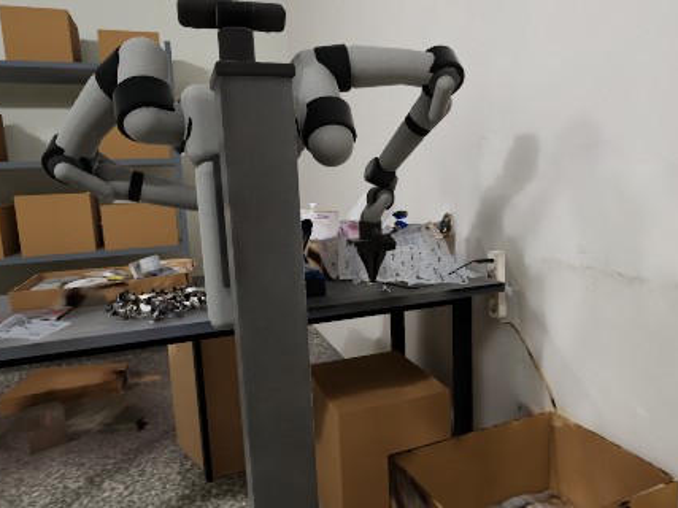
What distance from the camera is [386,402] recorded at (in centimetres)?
139.4

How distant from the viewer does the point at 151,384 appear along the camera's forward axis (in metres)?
2.74

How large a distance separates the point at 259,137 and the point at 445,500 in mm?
895

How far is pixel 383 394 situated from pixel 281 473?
70.6cm

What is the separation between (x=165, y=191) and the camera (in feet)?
3.41

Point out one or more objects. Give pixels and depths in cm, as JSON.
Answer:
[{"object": "flat box", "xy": [61, 315], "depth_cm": 118.2}, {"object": "white bag", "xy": [10, 327], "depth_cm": 107.7}, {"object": "white power strip", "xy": [499, 265], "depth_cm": 135.9}]

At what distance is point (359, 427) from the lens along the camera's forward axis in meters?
1.38

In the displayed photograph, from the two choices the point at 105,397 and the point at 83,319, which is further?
the point at 105,397

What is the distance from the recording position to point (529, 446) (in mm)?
1176

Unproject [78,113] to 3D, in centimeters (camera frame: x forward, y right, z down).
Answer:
(89.2, -45.7, -24.7)

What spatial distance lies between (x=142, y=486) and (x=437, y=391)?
3.742 ft

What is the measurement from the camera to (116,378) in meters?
2.63

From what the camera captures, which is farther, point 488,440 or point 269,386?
point 488,440

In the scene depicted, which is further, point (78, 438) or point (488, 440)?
point (78, 438)

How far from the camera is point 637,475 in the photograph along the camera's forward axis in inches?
38.39

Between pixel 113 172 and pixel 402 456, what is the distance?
83.3cm

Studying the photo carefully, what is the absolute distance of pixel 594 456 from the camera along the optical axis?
107.4 cm

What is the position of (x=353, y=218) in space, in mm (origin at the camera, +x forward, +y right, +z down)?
(1583, 46, -114)
